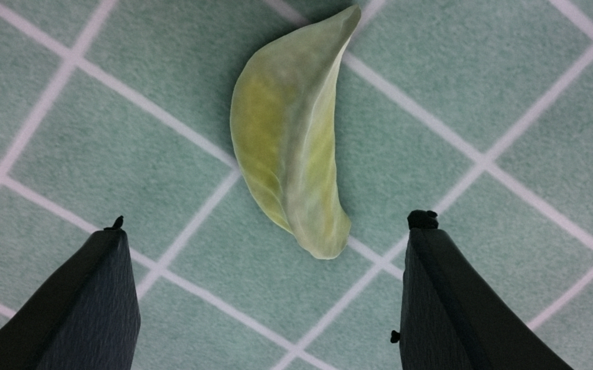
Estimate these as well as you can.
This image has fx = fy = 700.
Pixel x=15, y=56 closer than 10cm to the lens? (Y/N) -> N
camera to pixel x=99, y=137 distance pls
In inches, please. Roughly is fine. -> 7in
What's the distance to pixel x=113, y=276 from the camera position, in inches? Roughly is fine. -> 4in
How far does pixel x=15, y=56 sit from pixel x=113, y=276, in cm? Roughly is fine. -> 8cm
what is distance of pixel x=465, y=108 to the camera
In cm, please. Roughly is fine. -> 17cm
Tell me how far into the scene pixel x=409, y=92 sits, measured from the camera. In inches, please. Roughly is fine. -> 7in
